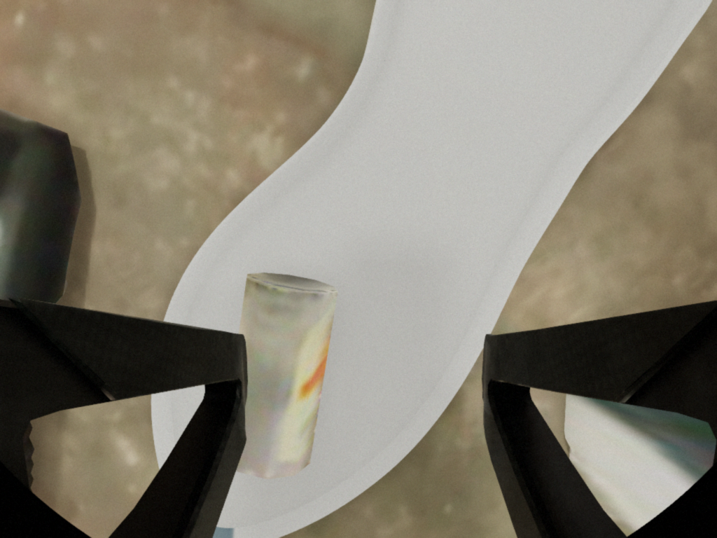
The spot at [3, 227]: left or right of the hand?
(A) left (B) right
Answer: (A)
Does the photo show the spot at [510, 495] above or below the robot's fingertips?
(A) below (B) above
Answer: (A)
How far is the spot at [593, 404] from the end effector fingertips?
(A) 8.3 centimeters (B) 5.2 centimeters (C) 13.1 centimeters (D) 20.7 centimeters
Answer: (C)
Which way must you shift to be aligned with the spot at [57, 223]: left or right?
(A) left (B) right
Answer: (A)
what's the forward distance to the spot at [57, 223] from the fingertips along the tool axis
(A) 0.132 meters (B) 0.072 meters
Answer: (B)
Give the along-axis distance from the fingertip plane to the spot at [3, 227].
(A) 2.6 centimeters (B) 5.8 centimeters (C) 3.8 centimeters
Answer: (B)
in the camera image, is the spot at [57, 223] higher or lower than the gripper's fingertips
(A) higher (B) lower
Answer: (A)
